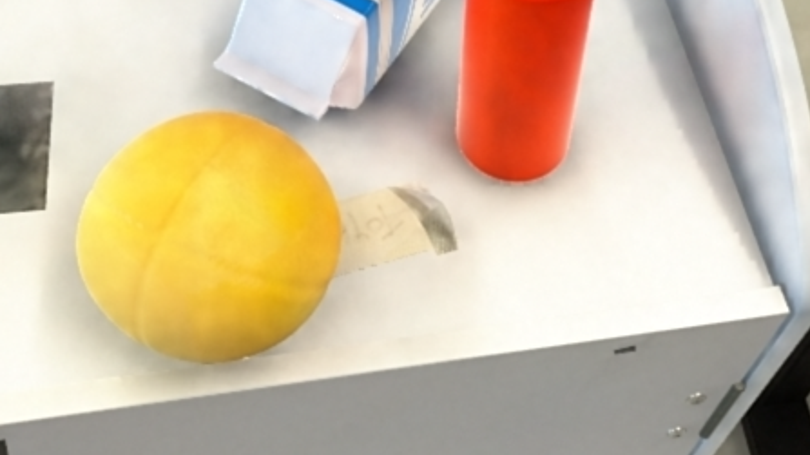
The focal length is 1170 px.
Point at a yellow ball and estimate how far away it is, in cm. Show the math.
Location: (254, 234)
Edge pixels: (119, 329), (302, 146)
Size in the image = sqrt((302 - 119)^2 + (329 - 146)^2) = 259 px
Physical size ≈ 6.4 cm
Distance from the camera = focal length * physical size / size in the image = 1170 * 6.4 / 259 = 28.9 cm
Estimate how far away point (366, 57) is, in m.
0.357
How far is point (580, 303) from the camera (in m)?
0.343
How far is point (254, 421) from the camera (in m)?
0.337
